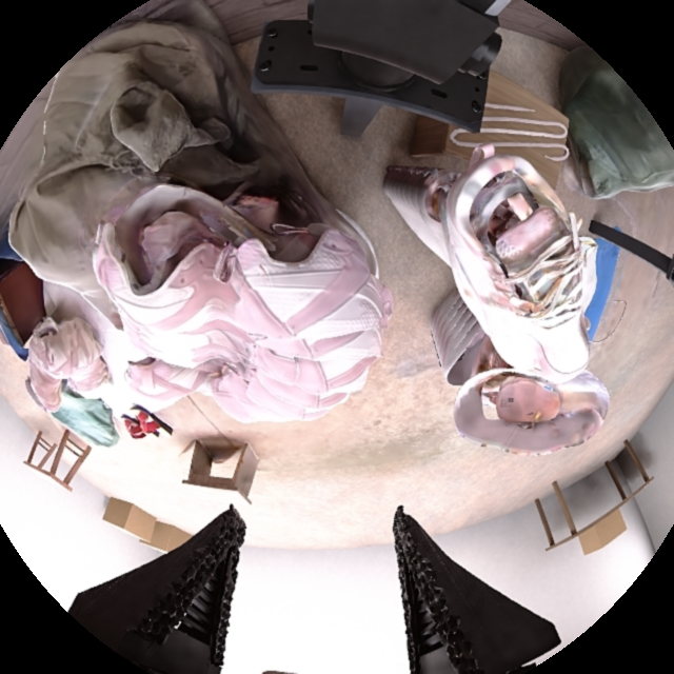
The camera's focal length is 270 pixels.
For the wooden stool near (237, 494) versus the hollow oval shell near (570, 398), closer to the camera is the hollow oval shell.
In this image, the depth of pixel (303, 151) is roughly 0.468 m.
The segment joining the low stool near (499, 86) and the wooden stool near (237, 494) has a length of 1.409 m.
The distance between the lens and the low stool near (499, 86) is 0.229 m.
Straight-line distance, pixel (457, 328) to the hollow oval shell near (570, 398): 0.303 m.
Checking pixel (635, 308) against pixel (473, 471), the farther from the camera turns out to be pixel (473, 471).
